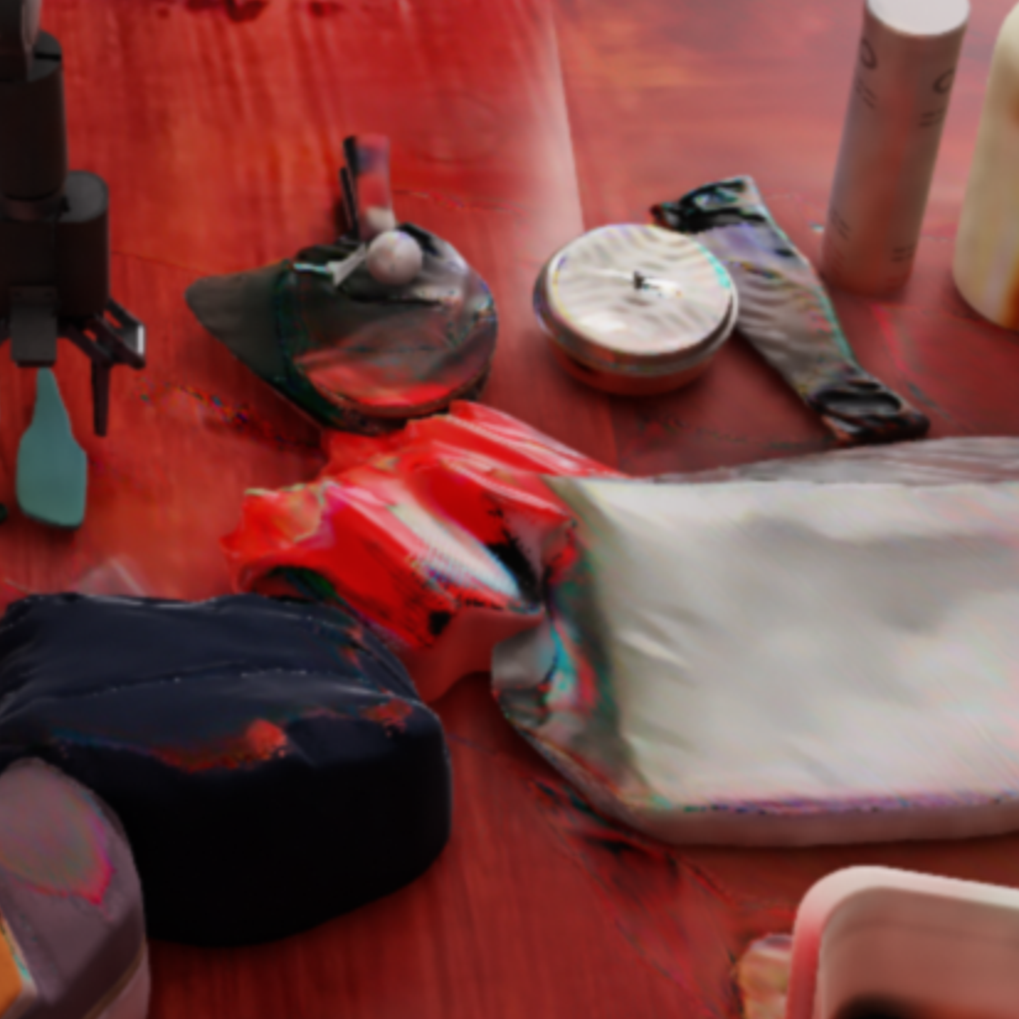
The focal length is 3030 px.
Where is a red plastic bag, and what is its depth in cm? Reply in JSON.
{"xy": [425, 519], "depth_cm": 190.2}
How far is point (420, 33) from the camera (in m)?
2.299
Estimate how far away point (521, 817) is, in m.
1.835
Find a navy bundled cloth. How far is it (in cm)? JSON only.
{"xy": [252, 734], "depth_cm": 167.3}
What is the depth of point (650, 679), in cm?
185.9
